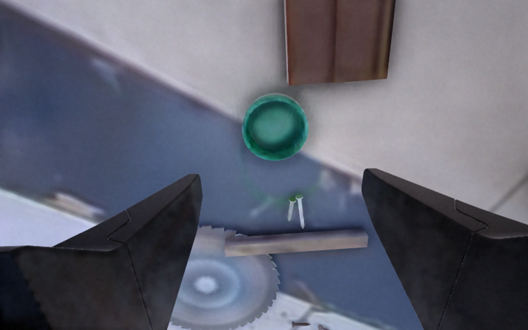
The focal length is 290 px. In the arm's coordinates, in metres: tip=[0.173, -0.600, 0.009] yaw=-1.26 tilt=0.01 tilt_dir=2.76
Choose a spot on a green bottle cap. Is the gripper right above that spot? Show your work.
Green bottle cap: pixel (287, 122)
Going straight down, the gripper lands at: (274, 126)
Error right in the picture ≈ 0.007 m
Error up in the picture ≈ 0.002 m
Picture right, in the arm's axes = (cos(yaw), sin(yaw)) = (cos(-1.26), sin(-1.26)) = (0.306, -0.952)
Picture up, in the arm's axes = (-sin(yaw), cos(yaw)) = (0.952, 0.306)
Move = error right * picture right + error up * picture up = 0.007 * (0.306, -0.952) + 0.002 * (0.952, 0.306) = (0.004, -0.006) m
New position = tip + move = (0.173, -0.600) + (0.004, -0.006) = (0.177, -0.606) m
Distance to move = sqrt(0.004^2 + (-0.006)^2) = 0.007 m
Lined up (within 0.02 m)? 0.007 < 0.02, so yes
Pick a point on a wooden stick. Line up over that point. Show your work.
Wooden stick: pixel (273, 240)
Going straight down, the gripper lands at: (274, 126)
Error right in the picture ≈ -0.002 m
Error up in the picture ≈ -0.084 m
Picture right, in the arm's axes = (cos(yaw), sin(yaw)) = (cos(-1.26), sin(-1.26)) = (0.306, -0.952)
Picture up, in the arm's axes = (-sin(yaw), cos(yaw)) = (0.952, 0.306)
Move = error right * picture right + error up * picture up = -0.002 * (0.306, -0.952) + (-0.084) * (0.952, 0.306) = (-0.081, -0.024) m
New position = tip + move = (0.173, -0.600) + (-0.081, -0.024) = (0.092, -0.624) m
Distance to move = sqrt((-0.081)^2 + (-0.024)^2) = 0.084 m
Lined up before the move (within 0.02 m)? 0.084 >= 0.02, so no
